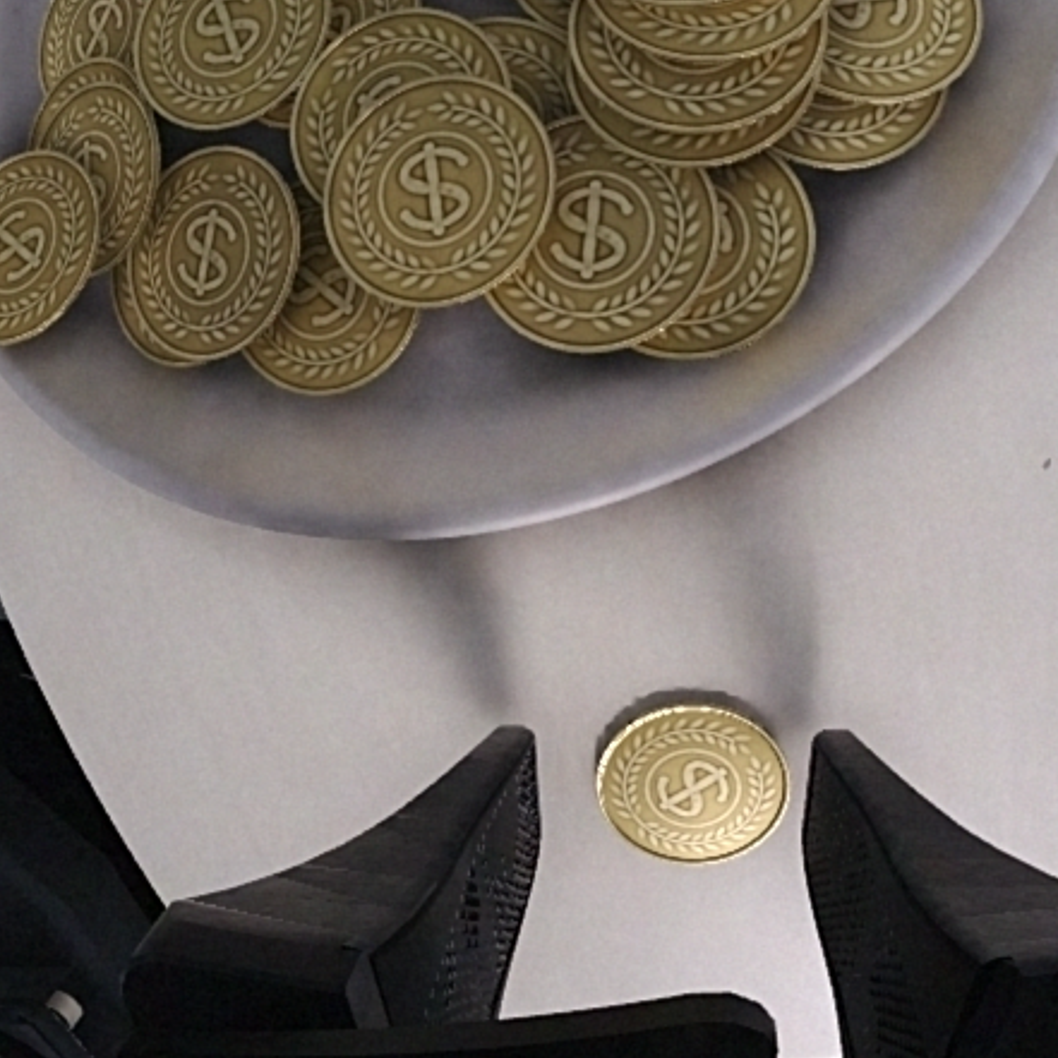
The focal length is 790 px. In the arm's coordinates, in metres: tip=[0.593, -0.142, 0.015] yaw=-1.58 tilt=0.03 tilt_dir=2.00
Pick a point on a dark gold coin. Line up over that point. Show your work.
Dark gold coin: pixel (85, 32)
Going straight down, the gripper lands at: (675, 743)
Offset right in the image: about -0.100 m
Offset up in the image: about 0.131 m
Image right, in the arm's axes = (cos(yaw), sin(yaw)) = (cos(-1.58), sin(-1.58)) = (-0.009, -1.000)
Image up, in the arm's axes = (-sin(yaw), cos(yaw)) = (1.000, -0.009)
Move = offset right * image right + offset up * image up = -0.100 * (-0.009, -1.000) + 0.131 * (1.000, -0.009) = (0.132, 0.099) m
Goal = tip + move = (0.593, -0.142) + (0.132, 0.099) = (0.725, -0.043) m
Length of the move = sqrt(0.132^2 + 0.099^2) = 0.165 m
Lined up before the move (within 0.02 m)? 0.165 >= 0.02, so no
